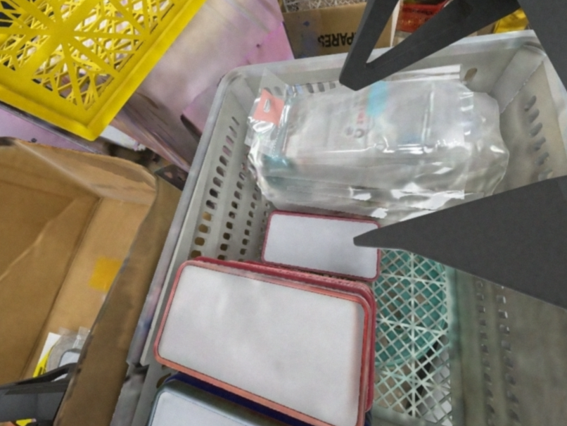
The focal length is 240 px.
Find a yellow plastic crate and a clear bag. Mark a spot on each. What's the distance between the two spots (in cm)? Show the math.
Yellow plastic crate: at (126, 81), depth ≈ 20.9 cm
Clear bag: at (390, 115), depth ≈ 22.5 cm
Offset across the image ≈ 23.5 cm
Depth offset = 22.5 − 20.9 = 1.6 cm
Total distance = √(offset across the image² + depth offset²) = √(23.5² + 1.6²) = 23.6 cm
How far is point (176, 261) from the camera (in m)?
0.23
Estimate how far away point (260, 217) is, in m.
0.38
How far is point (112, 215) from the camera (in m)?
0.44
